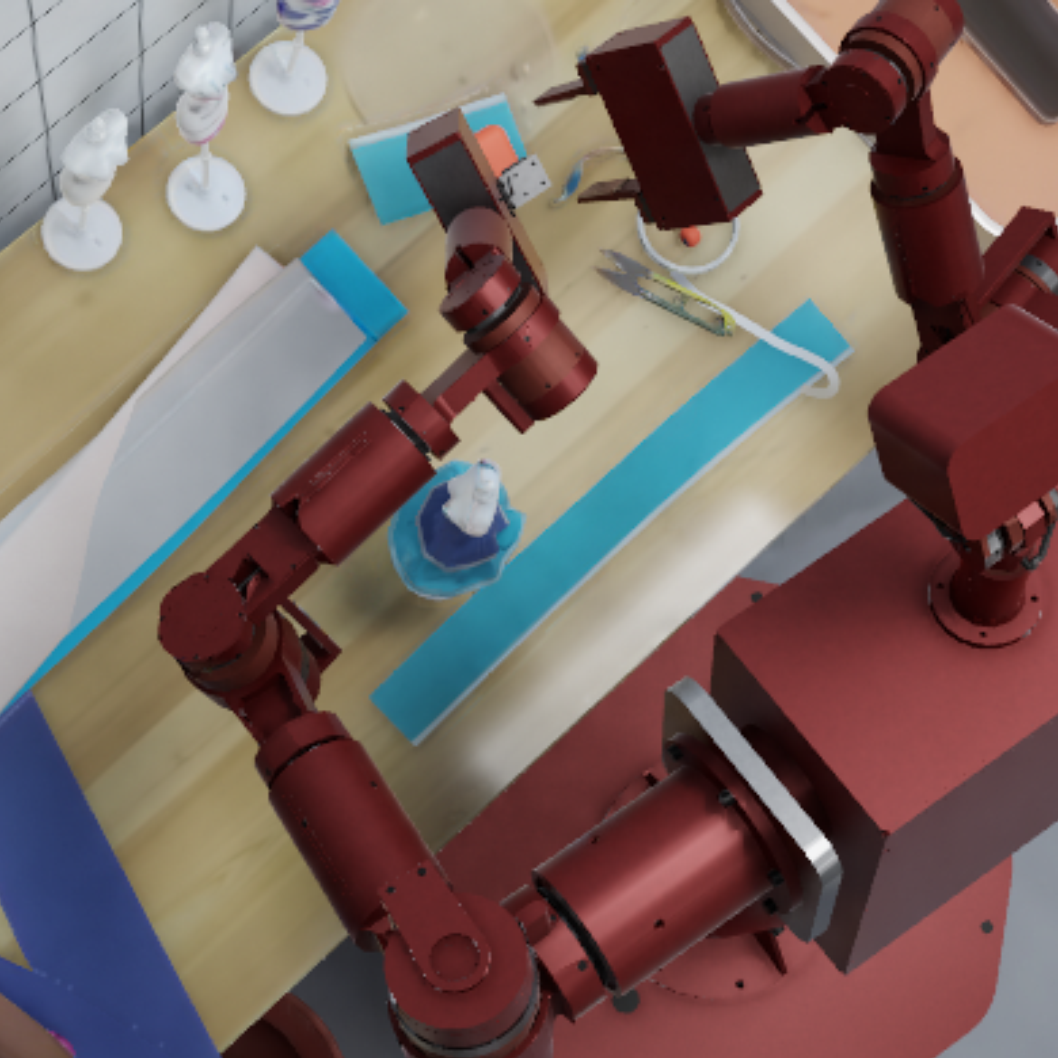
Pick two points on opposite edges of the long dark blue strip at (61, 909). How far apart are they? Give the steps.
Actual size ≈ 9.7 cm
Endpoints: (13, 935), (126, 876)
Size in the image = √((126 - 13)² + (935 - 876)²) = 127 px
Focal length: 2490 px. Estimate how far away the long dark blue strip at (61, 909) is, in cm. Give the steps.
Distance from the camera = focal length · actual size / size in the image = 2490 · 9.7 / 127 = 190.2 cm
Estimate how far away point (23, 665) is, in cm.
196.3
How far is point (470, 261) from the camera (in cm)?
170.2
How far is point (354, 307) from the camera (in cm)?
204.5
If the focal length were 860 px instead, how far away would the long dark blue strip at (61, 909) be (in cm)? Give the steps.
Distance from the camera = focal length · actual size / size in the image = 860 · 9.7 / 127 = 65.7 cm
